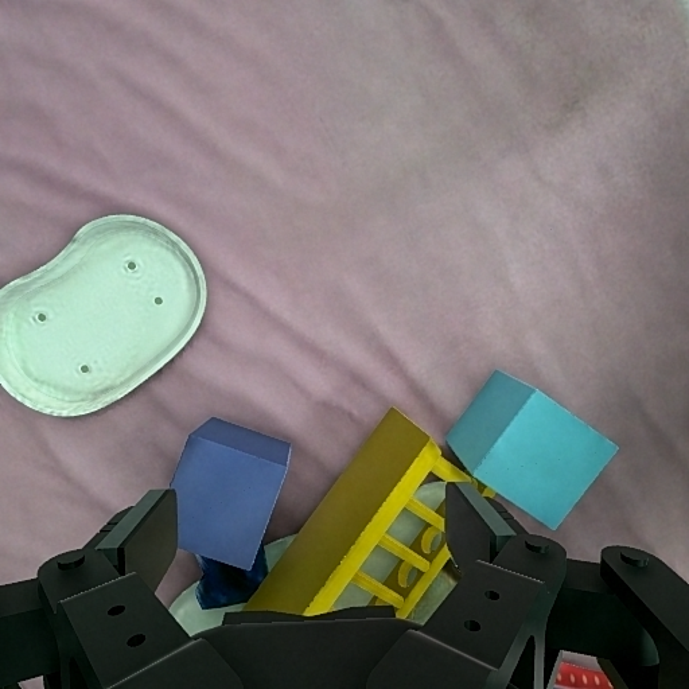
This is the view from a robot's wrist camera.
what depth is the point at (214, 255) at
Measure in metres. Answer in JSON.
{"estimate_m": 0.334}

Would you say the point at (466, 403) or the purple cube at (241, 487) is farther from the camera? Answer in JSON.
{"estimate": "point at (466, 403)"}

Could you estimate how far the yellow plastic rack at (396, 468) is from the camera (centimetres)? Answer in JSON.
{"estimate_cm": 29.0}

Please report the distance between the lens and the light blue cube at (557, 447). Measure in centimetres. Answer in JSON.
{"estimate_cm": 28.9}

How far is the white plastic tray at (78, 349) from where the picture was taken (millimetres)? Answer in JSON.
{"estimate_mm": 331}

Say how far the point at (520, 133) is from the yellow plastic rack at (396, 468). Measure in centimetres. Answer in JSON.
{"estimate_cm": 26.0}

